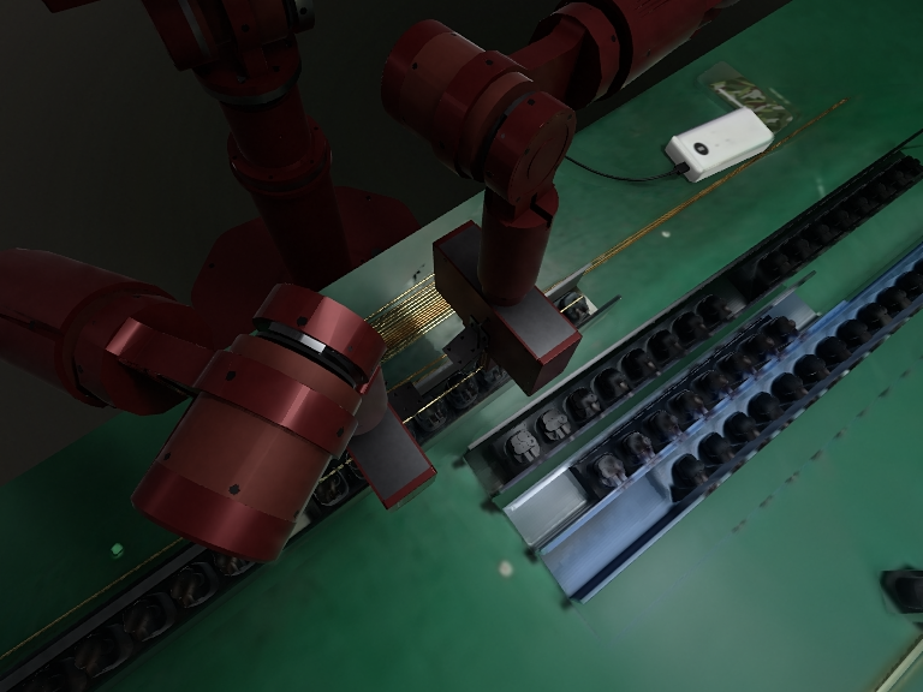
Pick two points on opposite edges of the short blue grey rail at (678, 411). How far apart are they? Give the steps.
Physical span ≈ 6.1 cm
Endpoints: (658, 386), (692, 429)
Span in the image = √((692 - 658)² + (429 - 386)²) = 55 px
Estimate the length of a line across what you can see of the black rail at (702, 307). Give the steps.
Physical span ≈ 5.8 cm
Endpoints: (690, 290), (719, 331)
Span in the image = √((719 - 690)² + (331 - 290)²) = 50 px
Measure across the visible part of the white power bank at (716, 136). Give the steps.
Physical span ≈ 7.8 cm
Endpoints: (709, 120), (730, 166)
Span in the image = √((730 - 709)² + (166 - 120)²) = 51 px
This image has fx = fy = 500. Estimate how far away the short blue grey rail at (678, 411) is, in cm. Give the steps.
Depth = focal length × physical span / span in the image = 500 × 6.1 / 55 = 55.5 cm
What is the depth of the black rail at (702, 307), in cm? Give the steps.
Depth = focal length × physical span / span in the image = 500 × 5.8 / 50 = 58.0 cm
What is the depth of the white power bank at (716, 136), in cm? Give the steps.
Depth = focal length × physical span / span in the image = 500 × 7.8 / 51 = 76.5 cm
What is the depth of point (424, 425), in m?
0.53
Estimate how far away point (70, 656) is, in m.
0.45
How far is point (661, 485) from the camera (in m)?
0.57
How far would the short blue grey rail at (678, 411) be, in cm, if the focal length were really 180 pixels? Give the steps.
Depth = focal length × physical span / span in the image = 180 × 6.1 / 55 = 20.0 cm
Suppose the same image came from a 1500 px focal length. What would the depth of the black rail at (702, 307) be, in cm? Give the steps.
Depth = focal length × physical span / span in the image = 1500 × 5.8 / 50 = 174.0 cm
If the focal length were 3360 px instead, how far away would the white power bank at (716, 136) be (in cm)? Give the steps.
Depth = focal length × physical span / span in the image = 3360 × 7.8 / 51 = 513.9 cm
